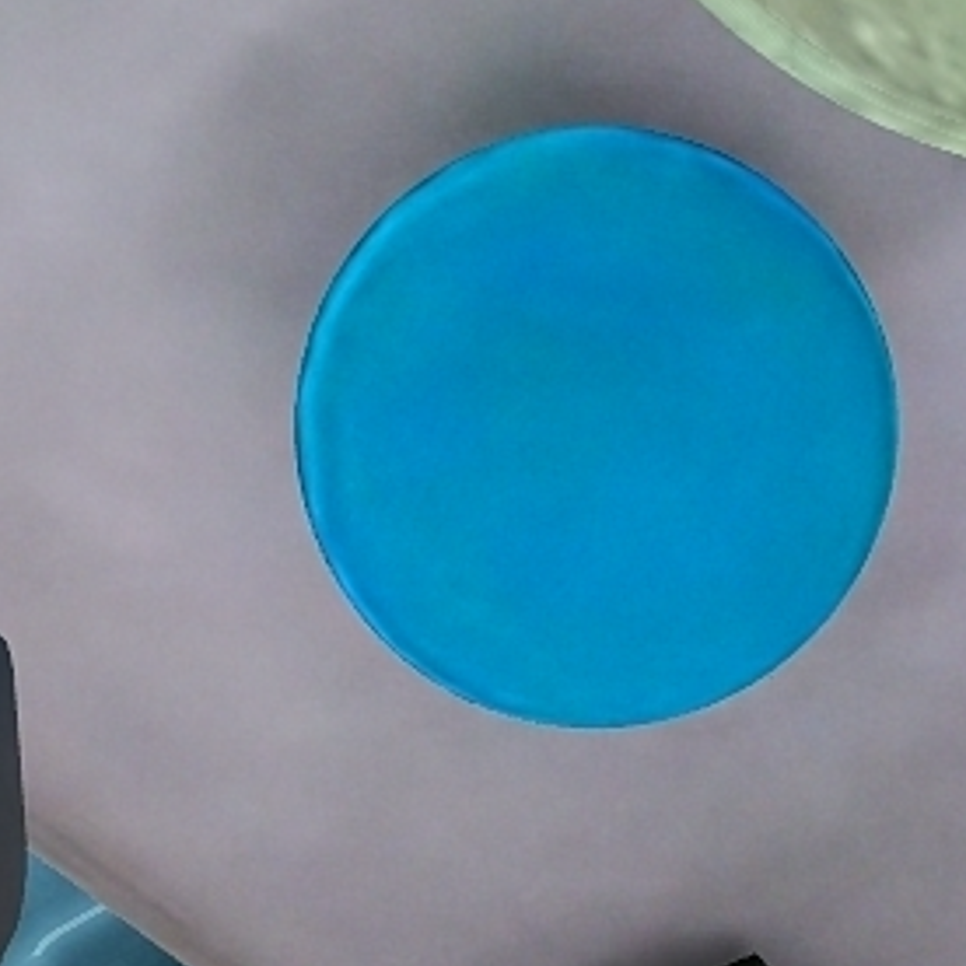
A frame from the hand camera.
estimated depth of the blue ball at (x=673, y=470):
19.6 centimetres
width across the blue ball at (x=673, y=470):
6.1 centimetres
